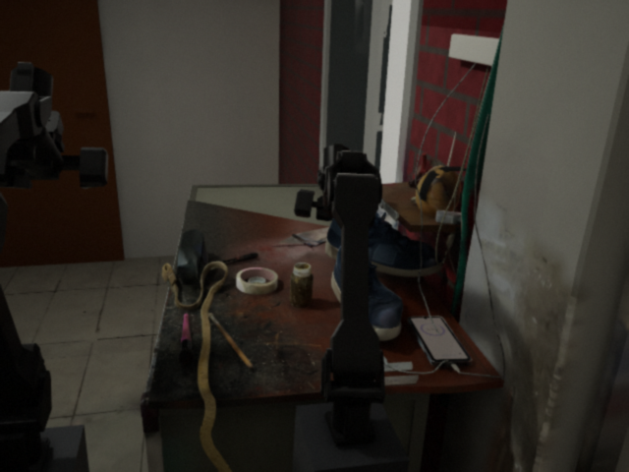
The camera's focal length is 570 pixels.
range to the smartphone at column 433, row 341: 109 centimetres
more distant: the white tape roll at column 261, row 286 or the long beige cord at column 209, row 451: the white tape roll
the paintbrush at column 245, row 361 distance from lens: 100 centimetres
direct distance the spot at pixel column 232, row 239–the long beige cord at column 209, row 451: 73 centimetres
